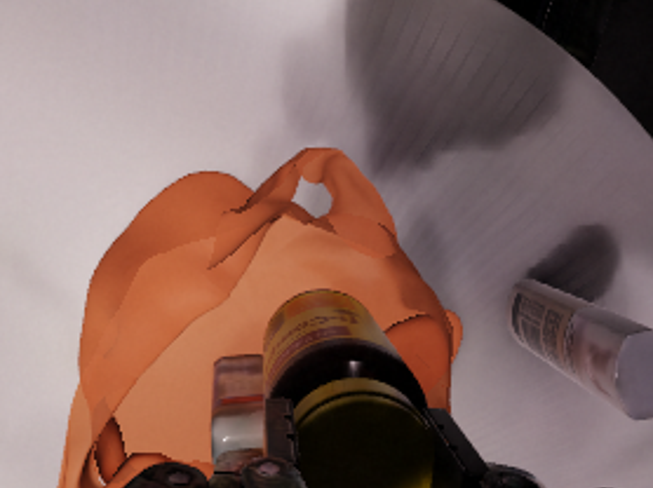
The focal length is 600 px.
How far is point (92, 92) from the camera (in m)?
0.36
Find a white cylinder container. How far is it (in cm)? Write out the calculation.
Location: (529, 327)
Endpoints: (535, 353), (560, 291)
Size in pixels = √((560 − 535)² + (353 − 291)²) = 67 px
Actual size ≈ 4.2 cm
Distance = focal length × actual size ÷ size in pixels = 600 × 4.2 ÷ 67 = 37.6 cm
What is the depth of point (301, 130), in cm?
37.2
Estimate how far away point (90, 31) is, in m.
0.36
